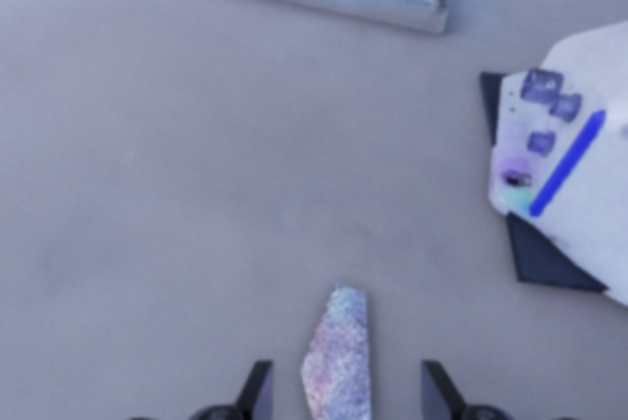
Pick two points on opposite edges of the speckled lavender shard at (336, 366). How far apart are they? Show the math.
Real span ≈ 3.3 cm
Endpoints: (301, 368), (368, 365)
Span in the image = √((368 − 301)² + (368 − 365)²) = 67 px
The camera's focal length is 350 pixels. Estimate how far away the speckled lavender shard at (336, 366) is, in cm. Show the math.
Depth = focal length × real span / span in the image = 350 × 3.3 / 67 = 17.2 cm
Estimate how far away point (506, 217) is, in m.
0.231
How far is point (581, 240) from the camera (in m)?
0.199
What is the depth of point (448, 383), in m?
0.115
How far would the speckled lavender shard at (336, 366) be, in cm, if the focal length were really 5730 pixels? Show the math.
Depth = focal length × real span / span in the image = 5730 × 3.3 / 67 = 282.2 cm
